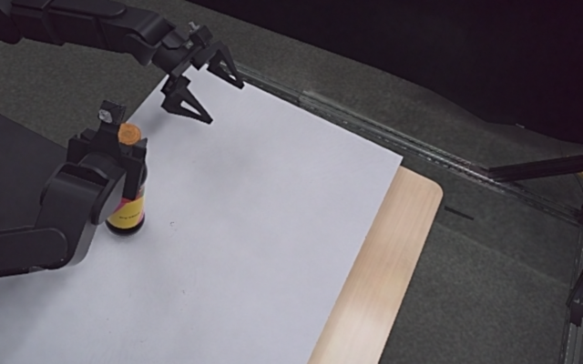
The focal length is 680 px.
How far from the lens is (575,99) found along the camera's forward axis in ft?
7.305

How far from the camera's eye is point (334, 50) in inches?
95.26

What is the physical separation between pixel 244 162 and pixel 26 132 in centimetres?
74.3

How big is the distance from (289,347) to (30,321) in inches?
15.58

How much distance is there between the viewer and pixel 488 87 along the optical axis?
2.259 m

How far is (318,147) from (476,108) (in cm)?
119.6

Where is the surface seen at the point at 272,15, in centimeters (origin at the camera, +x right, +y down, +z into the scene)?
(-6.5, -57.8, 236.9)

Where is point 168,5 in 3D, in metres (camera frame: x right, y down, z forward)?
(-0.441, -0.633, 2.447)

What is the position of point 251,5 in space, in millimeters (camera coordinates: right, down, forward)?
(-137, -613, 2370)

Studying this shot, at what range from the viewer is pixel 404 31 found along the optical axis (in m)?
2.243

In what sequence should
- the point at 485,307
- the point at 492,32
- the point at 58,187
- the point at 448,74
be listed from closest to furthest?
the point at 58,187 → the point at 485,307 → the point at 492,32 → the point at 448,74

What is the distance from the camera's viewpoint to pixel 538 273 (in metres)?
2.083

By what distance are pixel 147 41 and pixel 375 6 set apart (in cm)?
125.1

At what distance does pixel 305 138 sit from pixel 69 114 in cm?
103.7

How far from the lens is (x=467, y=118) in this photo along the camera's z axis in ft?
7.897

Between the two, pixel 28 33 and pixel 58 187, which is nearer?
pixel 58 187

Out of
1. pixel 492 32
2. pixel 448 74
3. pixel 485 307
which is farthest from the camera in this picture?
pixel 448 74

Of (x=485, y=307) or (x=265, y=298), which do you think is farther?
(x=485, y=307)

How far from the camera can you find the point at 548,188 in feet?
7.513

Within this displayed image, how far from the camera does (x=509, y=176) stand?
2176 mm

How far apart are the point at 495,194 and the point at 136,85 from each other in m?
1.214

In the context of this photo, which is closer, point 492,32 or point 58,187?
point 58,187

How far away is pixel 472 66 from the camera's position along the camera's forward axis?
225.1 cm
